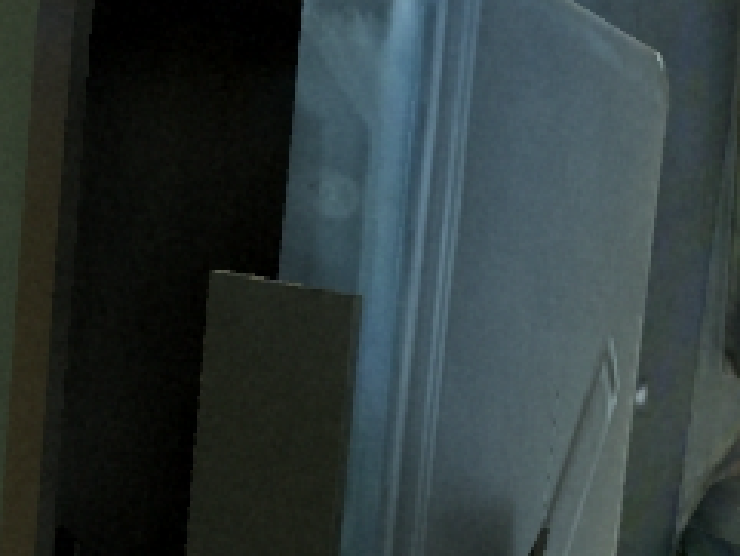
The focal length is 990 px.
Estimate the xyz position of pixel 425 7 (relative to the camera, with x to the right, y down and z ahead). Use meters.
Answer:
(0.004, -0.021, 0.074)

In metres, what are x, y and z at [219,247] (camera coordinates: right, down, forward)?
(-0.019, -0.004, 0.123)

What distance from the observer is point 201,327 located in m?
0.123

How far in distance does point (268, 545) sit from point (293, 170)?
30 millimetres

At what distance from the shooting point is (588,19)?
10.9 cm

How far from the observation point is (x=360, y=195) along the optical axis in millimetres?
76

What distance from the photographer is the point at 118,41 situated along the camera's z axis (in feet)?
0.359

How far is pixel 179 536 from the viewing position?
4.97 inches

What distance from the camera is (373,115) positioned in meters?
0.075

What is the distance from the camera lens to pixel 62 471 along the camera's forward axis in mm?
114

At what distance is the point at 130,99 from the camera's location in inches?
4.39

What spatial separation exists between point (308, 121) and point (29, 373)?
4.6cm

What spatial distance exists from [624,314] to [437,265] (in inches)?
2.67

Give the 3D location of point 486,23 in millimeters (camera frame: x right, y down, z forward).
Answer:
(9, -22, 83)

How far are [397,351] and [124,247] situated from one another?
49 mm

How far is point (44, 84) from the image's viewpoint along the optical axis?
10.1 cm
